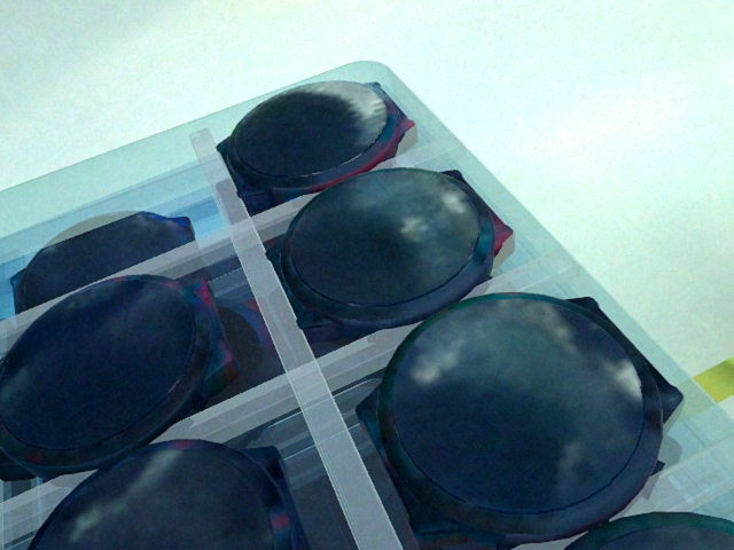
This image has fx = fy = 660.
distance from camera to the watch near [286, 165]? approx. 18.7 centimetres
For this image, determine the depth of the surface at [41, 438]. approx. 13.9 centimetres
how far away is the surface at [668, 385] from the camera in this shot approx. 12.5 centimetres
How far is the surface at [668, 385] away from the watch near [286, 165]? approx. 11.4 centimetres
Tell me the distance from the viewpoint to the surface at [524, 293]. approx. 14.3 centimetres
What is the distance between the camera and the surface at [510, 377]? approx. 12.8 centimetres
